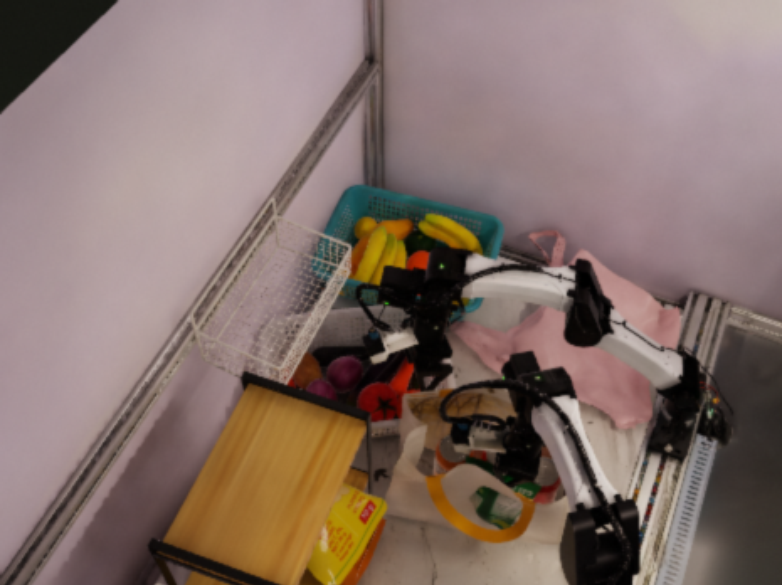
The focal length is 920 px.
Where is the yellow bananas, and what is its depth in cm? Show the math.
Position in the image: (436, 226)
Edges: (424, 220), (482, 249)
Span in pixels = √((482 − 424)² + (249 − 220)²) = 65 px
Physical span ≈ 13.7 cm
Depth = focal length × physical span / span in pixels = 920 × 13.7 / 65 = 193.9 cm
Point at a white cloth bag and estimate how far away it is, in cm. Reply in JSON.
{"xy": [407, 481], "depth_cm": 155.4}
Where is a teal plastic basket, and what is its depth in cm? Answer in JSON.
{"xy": [360, 197], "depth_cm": 197.5}
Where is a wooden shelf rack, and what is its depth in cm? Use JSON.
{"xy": [246, 486], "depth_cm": 129.8}
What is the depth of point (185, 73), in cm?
116.8
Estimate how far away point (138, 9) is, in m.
1.031
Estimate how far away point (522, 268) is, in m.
1.491
